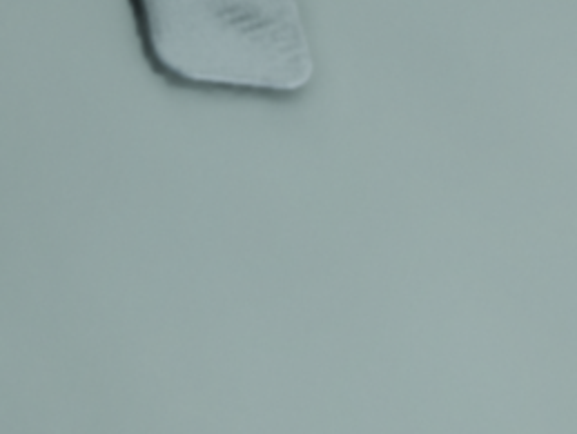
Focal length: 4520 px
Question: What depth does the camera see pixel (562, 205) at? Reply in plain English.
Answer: From where the picture was taken, pixel (562, 205) is about 1.89 metres away.

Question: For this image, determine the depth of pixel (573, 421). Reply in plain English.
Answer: The distance from the camera to pixel (573, 421) is 1.81 metres.

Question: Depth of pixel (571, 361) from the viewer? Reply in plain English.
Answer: Pixel (571, 361) appears at a camera distance of 1.83 metres.

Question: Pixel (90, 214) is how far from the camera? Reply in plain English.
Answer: Pixel (90, 214) has a depth from the camera of 1.77 metres.

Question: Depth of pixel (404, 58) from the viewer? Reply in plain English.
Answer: The camera sees pixel (404, 58) at a depth of 1.91 metres.

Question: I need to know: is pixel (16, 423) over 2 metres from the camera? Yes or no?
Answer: No

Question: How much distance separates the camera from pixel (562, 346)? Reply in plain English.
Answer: In this image, the depth of pixel (562, 346) is roughly 1.83 metres.

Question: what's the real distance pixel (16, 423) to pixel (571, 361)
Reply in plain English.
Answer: Between pixel (16, 423) and pixel (571, 361), the distance is 0.26 metres.

